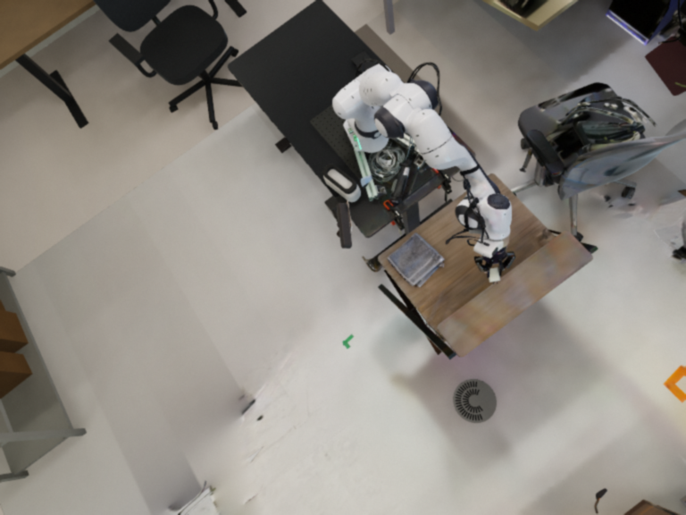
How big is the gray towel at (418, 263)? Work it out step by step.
Physical span ≈ 17.8 cm
Opposite edges: (401, 244), (430, 276)
Span in the image = √((430 - 401)² + (276 - 244)²) = 43 px
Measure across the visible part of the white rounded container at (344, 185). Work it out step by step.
Physical span ≈ 19.6 cm
Opposite edges: (323, 169), (359, 197)
Span in the image = √((359 - 323)² + (197 - 169)²) = 46 px
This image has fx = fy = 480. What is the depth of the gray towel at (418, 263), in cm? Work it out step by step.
Depth = focal length · physical span / span in the image = 480 · 17.8 / 43 = 198.7 cm
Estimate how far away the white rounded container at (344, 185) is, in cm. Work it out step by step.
Depth = focal length · physical span / span in the image = 480 · 19.6 / 46 = 204.5 cm
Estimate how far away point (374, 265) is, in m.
2.697
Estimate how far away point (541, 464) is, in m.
2.341
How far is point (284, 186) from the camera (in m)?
3.035
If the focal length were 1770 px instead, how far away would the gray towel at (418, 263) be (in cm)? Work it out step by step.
Depth = focal length · physical span / span in the image = 1770 · 17.8 / 43 = 732.7 cm
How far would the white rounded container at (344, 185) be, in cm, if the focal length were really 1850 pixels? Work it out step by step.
Depth = focal length · physical span / span in the image = 1850 · 19.6 / 46 = 788.3 cm
